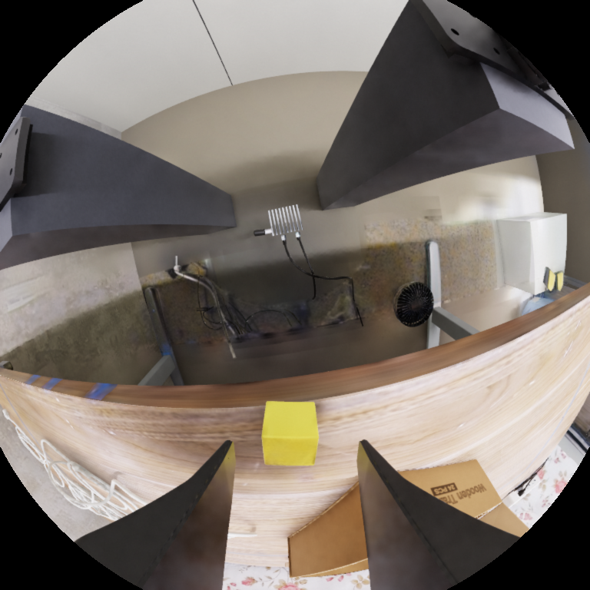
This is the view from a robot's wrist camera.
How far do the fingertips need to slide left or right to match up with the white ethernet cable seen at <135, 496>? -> Left by 0.149 m
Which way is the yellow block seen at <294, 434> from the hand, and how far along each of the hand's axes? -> Left by 0.001 m / up by 0.006 m / forward by 0.008 m
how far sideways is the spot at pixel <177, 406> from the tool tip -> Left by 0.069 m
